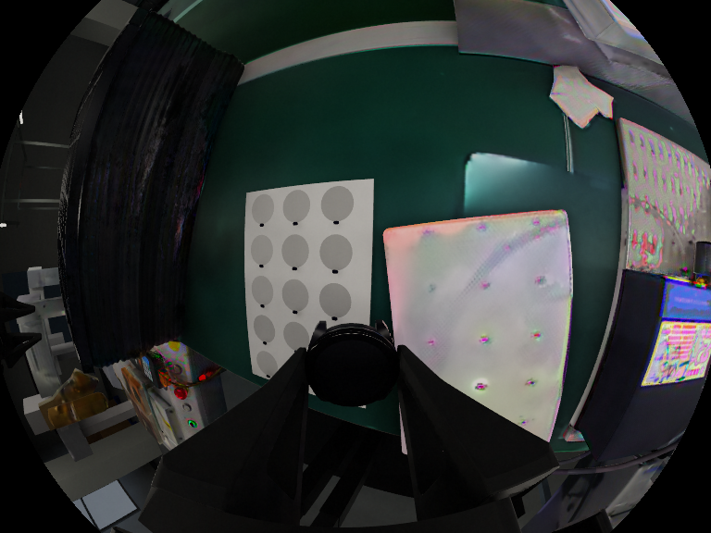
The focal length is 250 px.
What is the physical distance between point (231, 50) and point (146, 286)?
0.41 m

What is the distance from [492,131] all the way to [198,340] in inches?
18.51

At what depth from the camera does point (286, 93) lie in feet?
0.82

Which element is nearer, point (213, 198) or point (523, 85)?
point (523, 85)

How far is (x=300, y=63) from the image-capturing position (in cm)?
24.0

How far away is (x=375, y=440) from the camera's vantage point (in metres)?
0.66

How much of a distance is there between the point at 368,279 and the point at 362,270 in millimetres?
10

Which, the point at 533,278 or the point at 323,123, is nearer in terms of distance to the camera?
the point at 533,278

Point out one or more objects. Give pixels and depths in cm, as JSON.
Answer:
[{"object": "black compartment tray", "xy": [68, 264], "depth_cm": 15.0}, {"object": "round watch case", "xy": [353, 381], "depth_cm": 9.8}, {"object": "white wipe", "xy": [570, 86], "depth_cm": 13.2}]

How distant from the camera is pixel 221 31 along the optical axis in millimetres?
301

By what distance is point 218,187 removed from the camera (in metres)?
0.30

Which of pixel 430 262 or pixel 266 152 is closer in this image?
pixel 430 262

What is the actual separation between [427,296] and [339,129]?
18.1 centimetres

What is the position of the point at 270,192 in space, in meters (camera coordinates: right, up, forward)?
(-0.093, 0.082, 0.261)

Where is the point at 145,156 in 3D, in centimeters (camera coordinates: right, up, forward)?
(-24.8, 13.0, 20.8)

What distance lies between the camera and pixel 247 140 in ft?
0.90

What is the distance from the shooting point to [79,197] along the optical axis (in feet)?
0.48

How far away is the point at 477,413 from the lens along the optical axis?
5.1 centimetres
